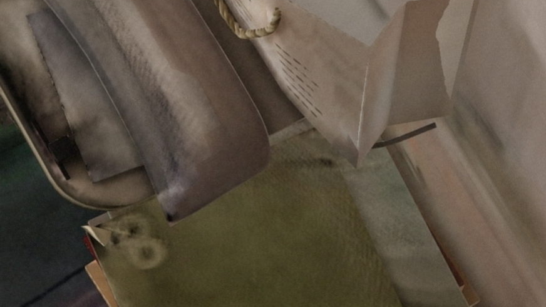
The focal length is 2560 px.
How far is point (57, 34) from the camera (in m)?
1.791
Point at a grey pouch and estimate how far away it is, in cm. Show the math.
Position in the image: (182, 77)
Opposite edges: (97, 74), (199, 14)
Size in the image = √((199 - 97)² + (74 - 14)²) = 118 px
Actual size ≈ 8.2 cm
Depth = focal length · actual size / size in the image = 2560 · 8.2 / 118 = 177.9 cm
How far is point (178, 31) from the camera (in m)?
1.765
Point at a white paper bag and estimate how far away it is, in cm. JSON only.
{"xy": [335, 46], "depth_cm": 161.9}
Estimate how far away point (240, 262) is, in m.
1.872
